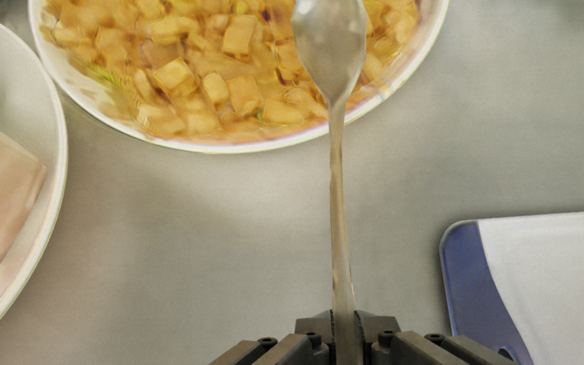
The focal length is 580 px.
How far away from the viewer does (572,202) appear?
0.330 metres

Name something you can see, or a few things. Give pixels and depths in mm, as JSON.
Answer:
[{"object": "golden food cube", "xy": [171, 74], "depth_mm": 323}, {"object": "metal spoon", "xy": [337, 61], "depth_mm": 290}]

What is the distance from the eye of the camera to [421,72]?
373 millimetres

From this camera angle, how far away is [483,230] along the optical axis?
0.315 meters

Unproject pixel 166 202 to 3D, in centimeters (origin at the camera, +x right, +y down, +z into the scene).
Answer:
(-7.5, 1.2, 34.6)

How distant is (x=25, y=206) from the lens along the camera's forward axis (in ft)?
1.003

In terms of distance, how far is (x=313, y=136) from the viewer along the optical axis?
304 millimetres

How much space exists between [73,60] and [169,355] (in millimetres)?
181

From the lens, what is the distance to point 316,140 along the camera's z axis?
1.170ft

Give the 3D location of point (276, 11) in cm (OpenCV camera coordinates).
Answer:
(-0.9, -10.7, 36.0)

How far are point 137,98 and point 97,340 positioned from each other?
135 millimetres

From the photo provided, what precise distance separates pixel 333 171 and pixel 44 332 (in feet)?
0.615

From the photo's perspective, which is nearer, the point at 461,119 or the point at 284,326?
the point at 284,326

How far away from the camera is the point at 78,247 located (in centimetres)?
33.7

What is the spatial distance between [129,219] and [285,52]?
0.438 feet

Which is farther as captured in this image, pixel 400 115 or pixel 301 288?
pixel 400 115

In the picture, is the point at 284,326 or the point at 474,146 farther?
the point at 474,146

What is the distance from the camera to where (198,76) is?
0.339m
